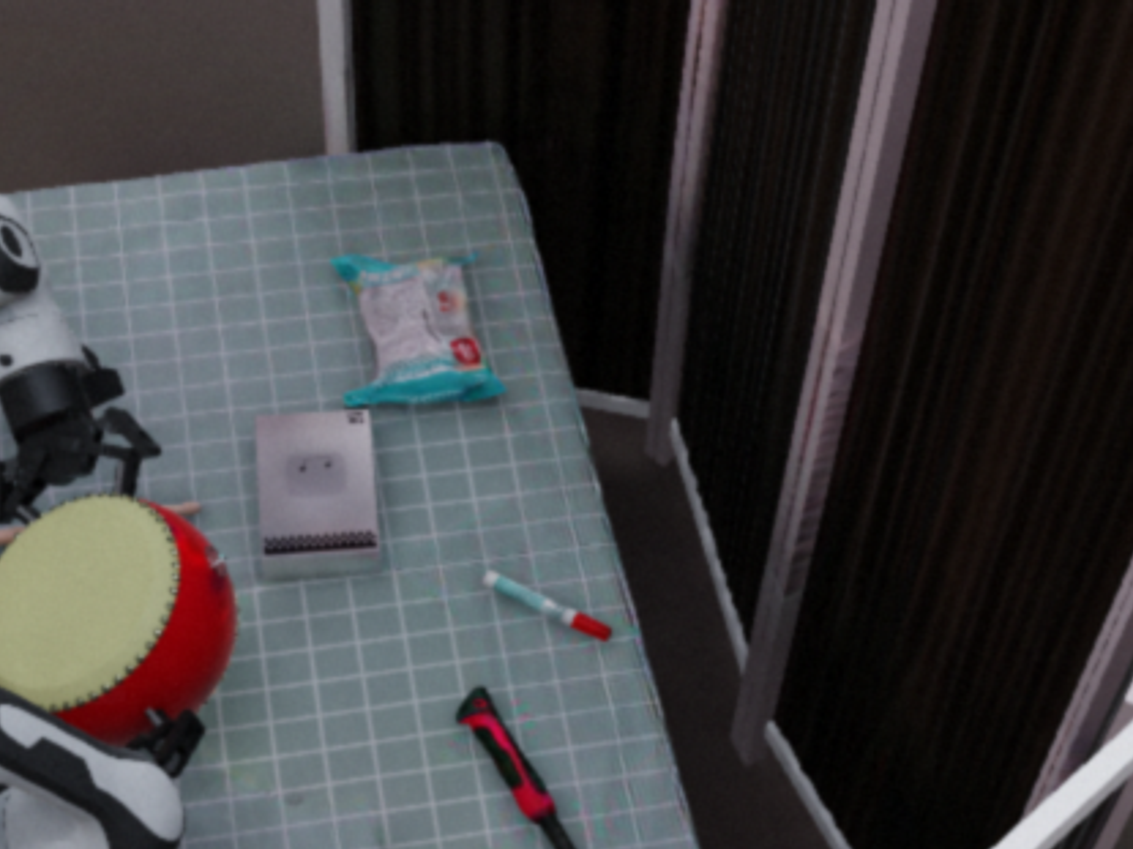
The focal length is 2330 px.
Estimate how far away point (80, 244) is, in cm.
255.0
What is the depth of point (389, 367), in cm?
246.8
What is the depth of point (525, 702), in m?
2.31
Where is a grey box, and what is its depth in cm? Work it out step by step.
Pixel: (356, 569)
Edge pixels: (264, 573), (382, 564)
Span in the image = √((382 − 264)² + (573 − 564)²) = 118 px
Real span ≈ 11.5 cm
Distance = focal length × real span / span in the image = 2330 × 11.5 / 118 = 227.1 cm
